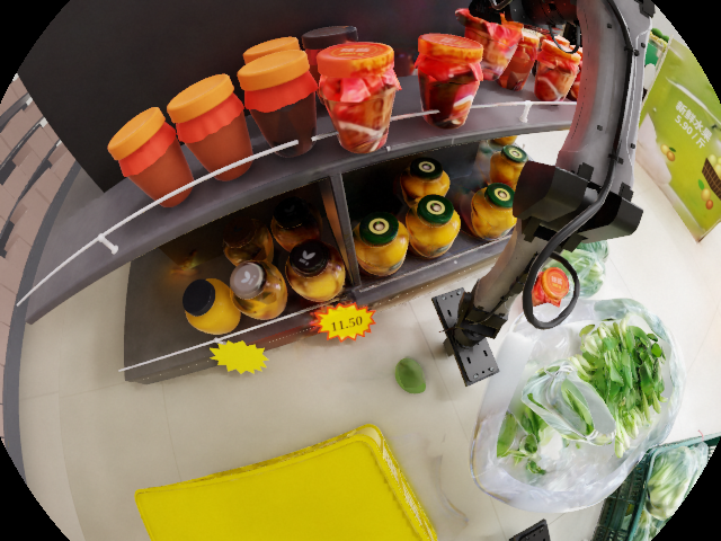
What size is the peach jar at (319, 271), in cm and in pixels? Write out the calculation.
Physical span ≈ 12.9 cm
Edges: (287, 261), (344, 280)
Span in the image = √((344 - 287)² + (280 - 261)²) = 60 px
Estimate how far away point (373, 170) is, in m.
0.674
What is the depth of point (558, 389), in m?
0.403
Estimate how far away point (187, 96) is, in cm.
23.2
